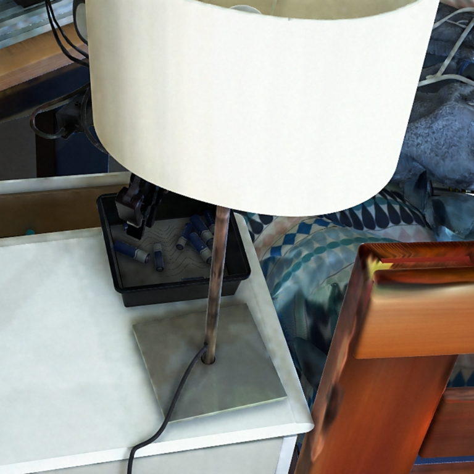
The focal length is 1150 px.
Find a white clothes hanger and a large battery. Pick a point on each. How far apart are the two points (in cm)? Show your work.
White clothes hanger: at (436, 78), depth ≈ 177.3 cm
Large battery: at (143, 256), depth ≈ 148.5 cm
Offset in the image plane ≈ 52.1 cm
Depth offset = 177.3 − 148.5 = 28.8 cm
Total distance = √(offset in the image plane² + depth offset²) = √(52.1² + 28.8²) = 59.5 cm
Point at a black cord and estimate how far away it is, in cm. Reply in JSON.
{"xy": [129, 472], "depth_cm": 132.6}
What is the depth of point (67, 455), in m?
1.30
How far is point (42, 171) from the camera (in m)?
2.00
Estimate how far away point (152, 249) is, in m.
1.51
